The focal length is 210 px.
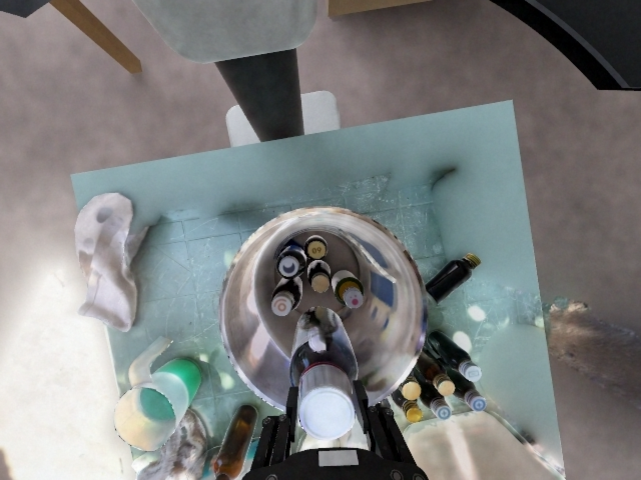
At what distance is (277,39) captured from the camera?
23.6 centimetres

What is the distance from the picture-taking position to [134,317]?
0.418 m

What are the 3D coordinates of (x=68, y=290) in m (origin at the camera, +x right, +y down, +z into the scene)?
(-1.366, 0.274, 1.151)

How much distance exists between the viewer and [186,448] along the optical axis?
0.407 m

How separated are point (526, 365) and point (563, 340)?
1282 mm

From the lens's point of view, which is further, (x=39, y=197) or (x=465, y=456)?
(x=39, y=197)

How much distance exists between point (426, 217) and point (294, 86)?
354mm

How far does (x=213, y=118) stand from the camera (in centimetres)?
114.0

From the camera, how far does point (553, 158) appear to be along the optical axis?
1197 millimetres

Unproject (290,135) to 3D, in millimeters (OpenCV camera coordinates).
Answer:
(-71, -250, 507)

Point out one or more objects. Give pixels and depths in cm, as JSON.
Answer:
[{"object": "brown bottle", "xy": [236, 432], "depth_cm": 38.1}, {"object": "measuring jug", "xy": [132, 419], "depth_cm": 37.2}, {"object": "white cloth", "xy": [106, 258], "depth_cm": 41.3}]

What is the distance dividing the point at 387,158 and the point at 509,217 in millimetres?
287

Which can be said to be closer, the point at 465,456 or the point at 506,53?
the point at 465,456

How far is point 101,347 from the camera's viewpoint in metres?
1.166

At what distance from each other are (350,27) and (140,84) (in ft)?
3.796

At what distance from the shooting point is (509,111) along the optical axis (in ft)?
1.439

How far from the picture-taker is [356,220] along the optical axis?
0.687 ft

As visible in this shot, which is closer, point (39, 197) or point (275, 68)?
point (275, 68)
